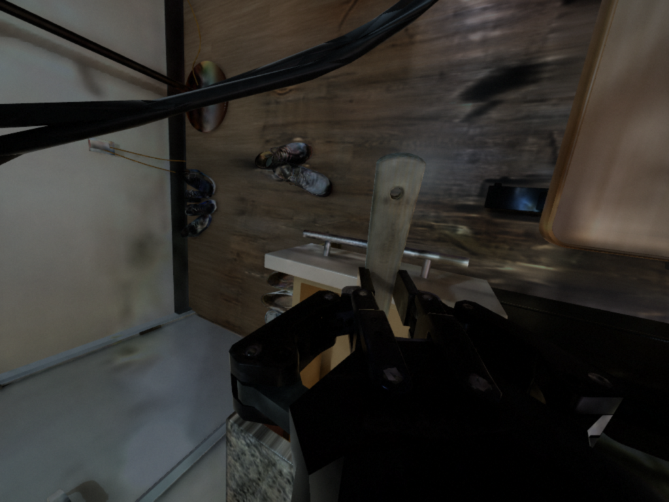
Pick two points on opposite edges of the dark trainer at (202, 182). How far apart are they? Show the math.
Actual size ≈ 24.0 cm
Endpoints: (183, 171), (215, 190)
Size in the image = √((215 − 183)² + (190 − 171)²) = 37 px
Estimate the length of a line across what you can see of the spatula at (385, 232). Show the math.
Actual size ≈ 2.5 cm
Endpoints: (369, 228), (406, 237)
Size in the image = √((406 − 369)² + (237 − 228)²) = 38 px
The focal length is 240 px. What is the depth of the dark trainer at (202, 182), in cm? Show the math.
Distance = focal length × actual size ÷ size in the image = 240 × 24.0 ÷ 37 = 155.7 cm
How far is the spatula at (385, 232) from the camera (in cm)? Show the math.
Distance = focal length × actual size ÷ size in the image = 240 × 2.5 ÷ 38 = 15.8 cm
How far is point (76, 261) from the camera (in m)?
1.231
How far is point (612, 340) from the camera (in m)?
0.518
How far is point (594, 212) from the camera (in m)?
0.192
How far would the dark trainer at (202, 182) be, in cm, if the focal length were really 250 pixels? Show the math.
Distance = focal length × actual size ÷ size in the image = 250 × 24.0 ÷ 37 = 162.2 cm
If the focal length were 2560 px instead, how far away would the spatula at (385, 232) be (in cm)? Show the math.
Distance = focal length × actual size ÷ size in the image = 2560 × 2.5 ÷ 38 = 168.4 cm
